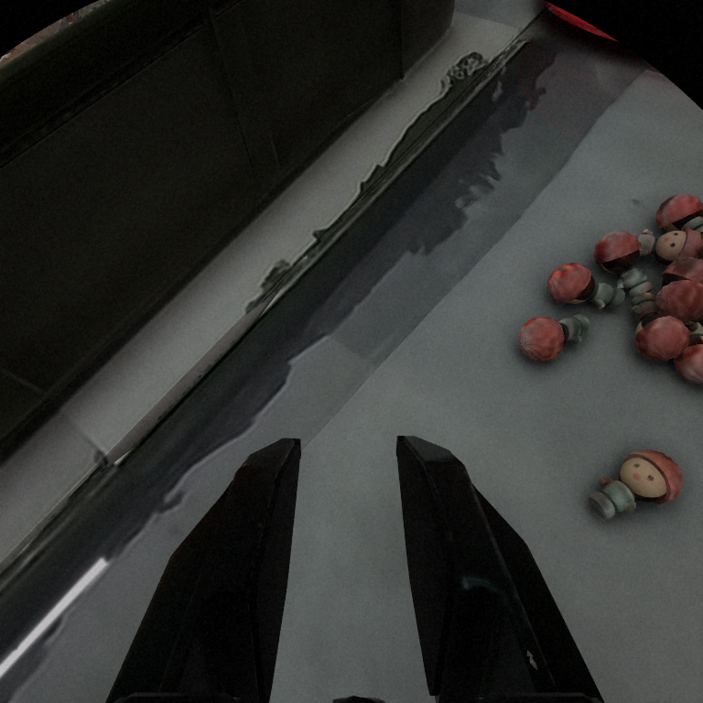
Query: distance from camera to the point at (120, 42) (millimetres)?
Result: I'd say 147 millimetres.
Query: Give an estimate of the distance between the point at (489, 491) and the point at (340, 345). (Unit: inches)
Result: Around 3.6 inches.
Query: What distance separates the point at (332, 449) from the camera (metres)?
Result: The point at (332, 449) sits about 0.182 metres away.
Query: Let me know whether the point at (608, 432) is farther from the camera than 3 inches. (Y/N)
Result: Y
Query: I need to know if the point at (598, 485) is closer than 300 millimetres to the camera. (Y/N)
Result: Y
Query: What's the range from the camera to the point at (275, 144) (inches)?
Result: I'd estimate 9.6 inches.
